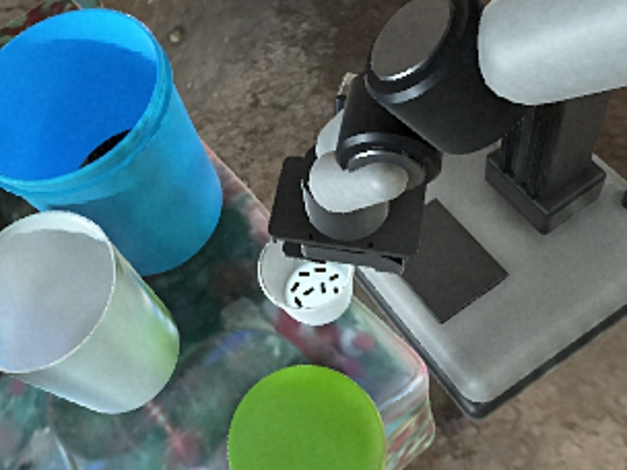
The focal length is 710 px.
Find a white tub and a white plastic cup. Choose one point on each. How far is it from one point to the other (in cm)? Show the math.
White tub: pixel (69, 320), depth ≈ 70.1 cm
White plastic cup: pixel (277, 271), depth ≈ 66.3 cm
Offset in the image plane ≈ 21.1 cm
Depth offset = 70.1 - 66.3 = 3.8 cm
Total distance = sqrt(offset in the image plane^2 + depth offset^2) = sqrt(21.1^2 + 3.8^2) = 21.4 cm
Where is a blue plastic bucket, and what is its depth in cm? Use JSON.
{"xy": [157, 223], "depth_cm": 64.9}
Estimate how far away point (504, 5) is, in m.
0.294
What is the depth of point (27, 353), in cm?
63.5
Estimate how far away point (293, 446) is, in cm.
60.2
